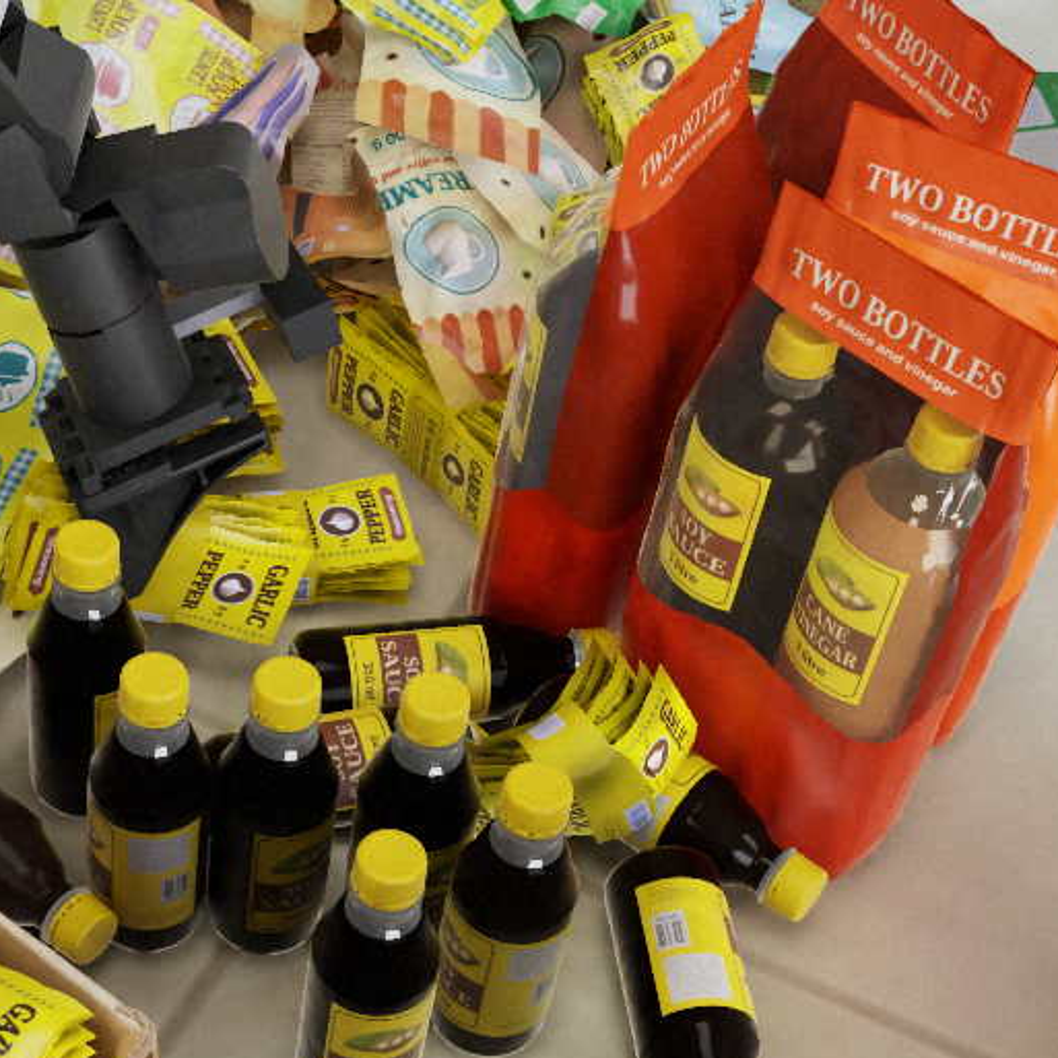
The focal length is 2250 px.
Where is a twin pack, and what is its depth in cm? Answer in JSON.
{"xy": [815, 487], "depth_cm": 100.7}
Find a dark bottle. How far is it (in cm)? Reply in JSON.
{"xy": [159, 776], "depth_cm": 101.4}
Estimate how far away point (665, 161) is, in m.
1.053
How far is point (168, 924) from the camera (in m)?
1.089
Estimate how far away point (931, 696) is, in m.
1.064
